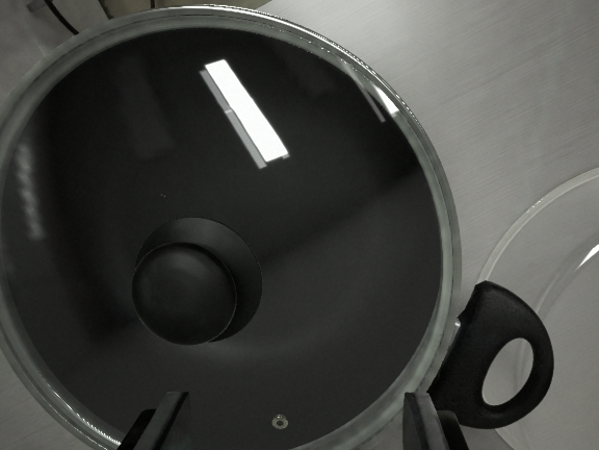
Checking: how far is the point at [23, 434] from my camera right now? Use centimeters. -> 43.3
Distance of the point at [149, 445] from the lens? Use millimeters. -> 140
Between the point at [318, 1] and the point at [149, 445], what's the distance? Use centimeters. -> 29.6
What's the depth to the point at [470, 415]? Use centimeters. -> 29.3
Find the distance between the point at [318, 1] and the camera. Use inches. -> 13.8
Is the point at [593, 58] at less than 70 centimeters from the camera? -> yes
